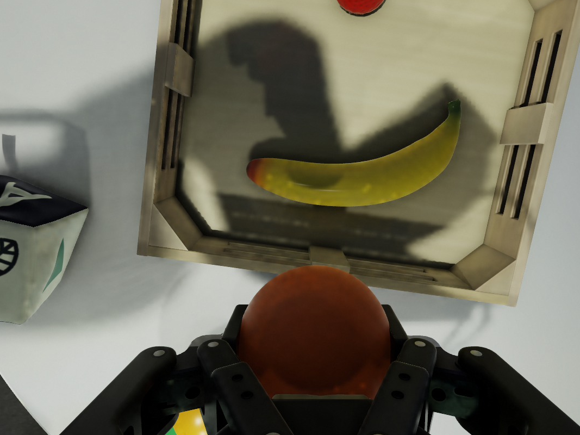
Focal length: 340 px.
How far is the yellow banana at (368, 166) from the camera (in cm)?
27.2
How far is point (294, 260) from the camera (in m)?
0.285
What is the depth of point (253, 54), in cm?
29.0
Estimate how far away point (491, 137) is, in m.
0.304
